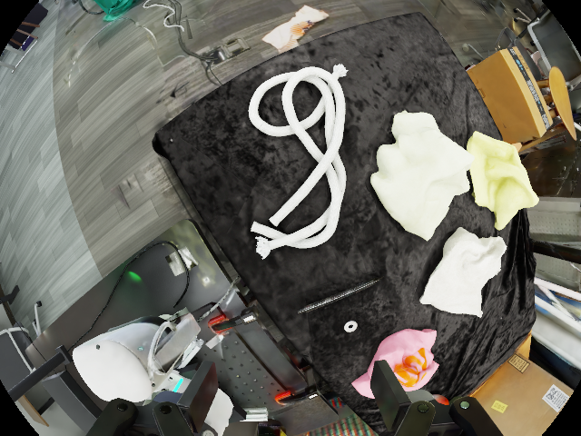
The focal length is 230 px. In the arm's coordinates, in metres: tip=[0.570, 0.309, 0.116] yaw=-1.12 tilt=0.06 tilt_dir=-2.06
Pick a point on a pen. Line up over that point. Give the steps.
Pen: at (312, 306)
Spot straight below the gripper: (286, 265)
Offset right in the image ≈ 0.039 m
Offset up in the image ≈ -0.064 m
Image right, in the arm's axes = (cos(yaw), sin(yaw)) = (cos(-1.12), sin(-1.12)) = (0.436, -0.900)
Image up, in the arm's axes = (-sin(yaw), cos(yaw)) = (0.900, 0.436)
Move = offset right * image right + offset up * image up = 0.039 * (0.436, -0.900) + (-0.064) * (0.900, 0.436) = (-0.041, -0.063) m
New position = tip + move = (0.570, 0.309) + (-0.041, -0.063) = (0.529, 0.246) m
Distance to move = sqrt((-0.041)^2 + (-0.063)^2) = 0.075 m
Lined up before the move (within 0.02 m)? 0.075 >= 0.02, so no
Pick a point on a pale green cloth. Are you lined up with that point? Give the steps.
Pale green cloth: at (415, 183)
Spot straight below the gripper: (286, 265)
Offset right in the image ≈ 0.169 m
Offset up in the image ≈ 0.118 m
Image right, in the arm's axes = (cos(yaw), sin(yaw)) = (cos(-1.12), sin(-1.12)) = (0.436, -0.900)
Image up, in the arm's axes = (-sin(yaw), cos(yaw)) = (0.900, 0.436)
Move = offset right * image right + offset up * image up = 0.169 * (0.436, -0.900) + 0.118 * (0.900, 0.436) = (0.180, -0.101) m
New position = tip + move = (0.570, 0.309) + (0.180, -0.101) = (0.750, 0.208) m
Distance to move = sqrt(0.180^2 + (-0.101)^2) = 0.206 m
Lined up (within 0.02 m)? 0.206 >= 0.02, so no
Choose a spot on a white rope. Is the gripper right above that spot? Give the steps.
White rope: at (340, 104)
Spot straight below the gripper: (286, 265)
Offset right in the image ≈ 0.076 m
Offset up in the image ≈ 0.230 m
Image right, in the arm's axes = (cos(yaw), sin(yaw)) = (cos(-1.12), sin(-1.12)) = (0.436, -0.900)
Image up, in the arm's axes = (-sin(yaw), cos(yaw)) = (0.900, 0.436)
Move = offset right * image right + offset up * image up = 0.076 * (0.436, -0.900) + 0.230 * (0.900, 0.436) = (0.240, 0.032) m
New position = tip + move = (0.570, 0.309) + (0.240, 0.032) = (0.810, 0.341) m
Distance to move = sqrt(0.240^2 + 0.032^2) = 0.242 m
Lined up (within 0.02 m)? 0.242 >= 0.02, so no
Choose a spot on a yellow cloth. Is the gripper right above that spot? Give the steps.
Yellow cloth: at (507, 183)
Spot straight below the gripper: (286, 265)
Offset right in the image ≈ 0.392 m
Offset up in the image ≈ 0.133 m
Image right, in the arm's axes = (cos(yaw), sin(yaw)) = (cos(-1.12), sin(-1.12)) = (0.436, -0.900)
Image up, in the arm's axes = (-sin(yaw), cos(yaw)) = (0.900, 0.436)
Move = offset right * image right + offset up * image up = 0.392 * (0.436, -0.900) + 0.133 * (0.900, 0.436) = (0.291, -0.295) m
New position = tip + move = (0.570, 0.309) + (0.291, -0.295) = (0.861, 0.014) m
Distance to move = sqrt(0.291^2 + (-0.295)^2) = 0.414 m
Lined up (within 0.02 m)? 0.414 >= 0.02, so no
